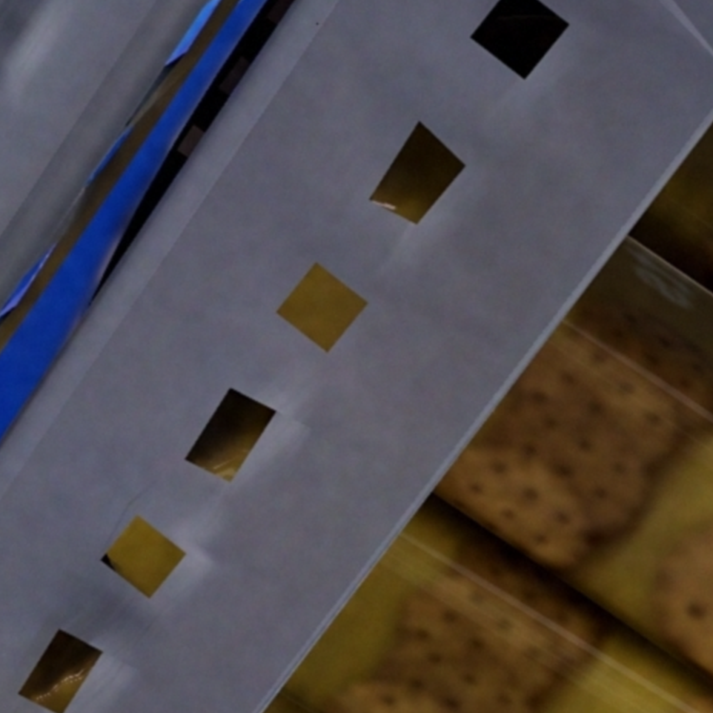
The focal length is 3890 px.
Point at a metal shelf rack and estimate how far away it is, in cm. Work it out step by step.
Position in the image: (323, 521)
Opposite edges: (24, 402), (325, 631)
Span in pixels = √((325 − 24)² + (631 − 402)²) = 378 px
True span ≈ 4.0 cm
Distance from the camera = focal length × true span ÷ span in pixels = 3890 × 4.0 ÷ 378 = 41.2 cm
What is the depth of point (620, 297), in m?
0.630
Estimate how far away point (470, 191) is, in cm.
38.8
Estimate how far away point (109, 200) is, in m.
0.630
